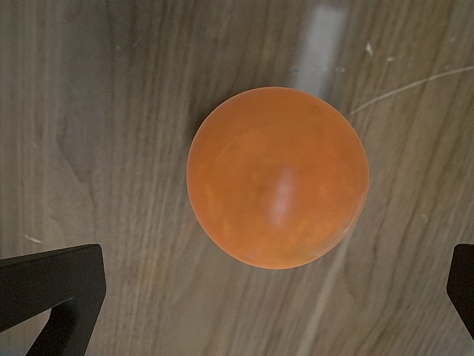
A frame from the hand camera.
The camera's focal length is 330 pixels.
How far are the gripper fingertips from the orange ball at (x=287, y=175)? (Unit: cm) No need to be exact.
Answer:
3 cm
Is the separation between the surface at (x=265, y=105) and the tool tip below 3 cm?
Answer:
No
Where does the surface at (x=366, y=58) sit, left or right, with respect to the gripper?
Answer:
Right
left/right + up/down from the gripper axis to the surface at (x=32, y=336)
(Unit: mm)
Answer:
146 mm to the left / 116 mm down
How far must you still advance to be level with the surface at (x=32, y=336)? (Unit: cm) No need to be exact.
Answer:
11 cm
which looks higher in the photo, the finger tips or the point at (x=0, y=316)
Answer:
The finger tips
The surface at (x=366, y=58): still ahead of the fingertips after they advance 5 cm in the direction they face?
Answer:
Yes
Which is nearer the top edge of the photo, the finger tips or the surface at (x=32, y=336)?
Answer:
The finger tips
